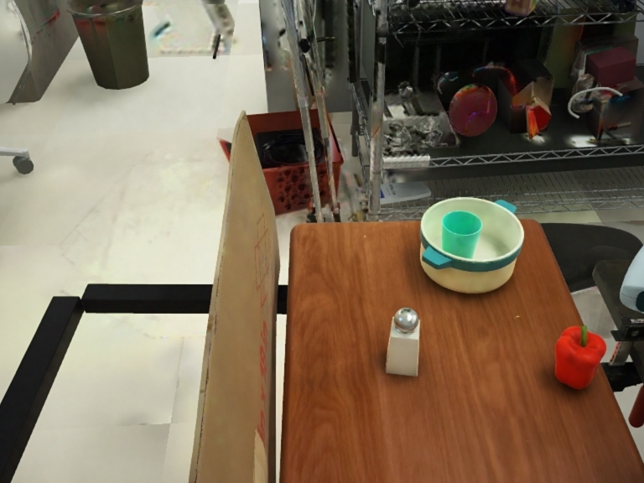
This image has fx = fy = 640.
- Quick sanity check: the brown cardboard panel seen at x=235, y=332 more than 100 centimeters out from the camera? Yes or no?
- no
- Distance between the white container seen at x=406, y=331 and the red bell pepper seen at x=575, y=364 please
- 17.2 centimeters
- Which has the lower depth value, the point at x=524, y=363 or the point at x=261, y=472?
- the point at x=261, y=472
